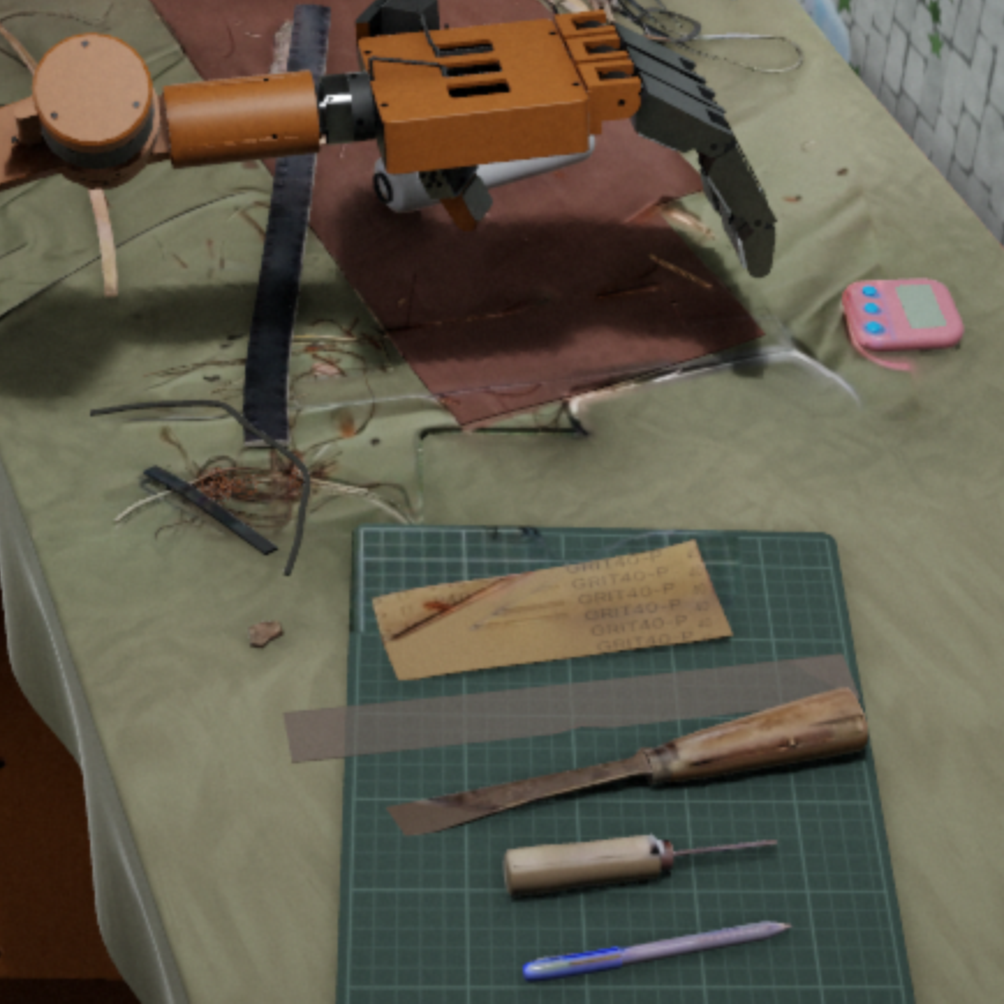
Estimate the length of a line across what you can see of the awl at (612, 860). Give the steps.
Actual size ≈ 15.3 cm
Endpoints: (504, 874), (776, 839)
Apparent size = √((776 − 504)² + (874 − 839)²) = 274 px
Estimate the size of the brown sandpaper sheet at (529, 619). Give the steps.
Actual size ≈ 20.2 cm
Endpoints: (384, 645), (714, 587)
Apparent size = √((714 − 384)² + (645 − 587)²) = 335 px
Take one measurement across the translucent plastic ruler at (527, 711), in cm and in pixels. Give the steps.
Actual size ≈ 33.0 cm
Endpoints: (287, 737), (853, 678)
Apparent size = √((853 − 287)² + (737 − 678)²) = 569 px
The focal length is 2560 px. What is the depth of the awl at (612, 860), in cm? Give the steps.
Depth = focal length × actual size ÷ apparent size = 2560 × 15.3 ÷ 274 = 142.9 cm
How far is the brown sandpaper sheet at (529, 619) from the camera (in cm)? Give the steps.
Depth = focal length × actual size ÷ apparent size = 2560 × 20.2 ÷ 335 = 154.4 cm
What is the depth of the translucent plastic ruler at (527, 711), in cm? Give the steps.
Depth = focal length × actual size ÷ apparent size = 2560 × 33.0 ÷ 569 = 148.5 cm
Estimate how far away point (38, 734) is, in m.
2.002
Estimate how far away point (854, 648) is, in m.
1.538
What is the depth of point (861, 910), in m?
1.380
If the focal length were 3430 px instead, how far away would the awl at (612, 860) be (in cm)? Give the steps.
Depth = focal length × actual size ÷ apparent size = 3430 × 15.3 ÷ 274 = 191.5 cm
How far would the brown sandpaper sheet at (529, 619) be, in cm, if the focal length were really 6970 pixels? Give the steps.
Depth = focal length × actual size ÷ apparent size = 6970 × 20.2 ÷ 335 = 420.3 cm
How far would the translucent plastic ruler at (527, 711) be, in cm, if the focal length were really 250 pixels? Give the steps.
Depth = focal length × actual size ÷ apparent size = 250 × 33.0 ÷ 569 = 14.5 cm
